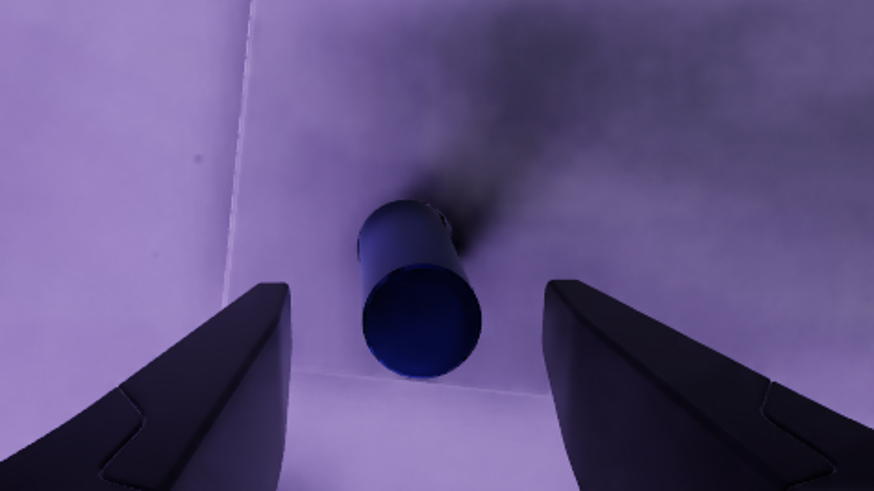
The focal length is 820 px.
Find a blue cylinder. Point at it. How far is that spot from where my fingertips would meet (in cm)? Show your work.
Where the fingertips would meet: at (416, 319), depth ≈ 11.0 cm
Blue cylinder: at (413, 319), depth ≈ 10.8 cm
Forward = object depth - fingertip depth = 10.8 - 11.0 = -0.2 cm
Right of the fingertips ≈ -0.1 cm
Down from the fingertips ≈ 0.0 cm
Total distance = sqrt(forward^2 + right^2 + down^2) = sqrt((-0.2)^2 + (-0.1)^2 + 0.0^2) = 0.2 cm
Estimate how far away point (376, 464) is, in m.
0.163
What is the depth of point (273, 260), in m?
0.143
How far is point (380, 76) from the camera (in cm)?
14.0
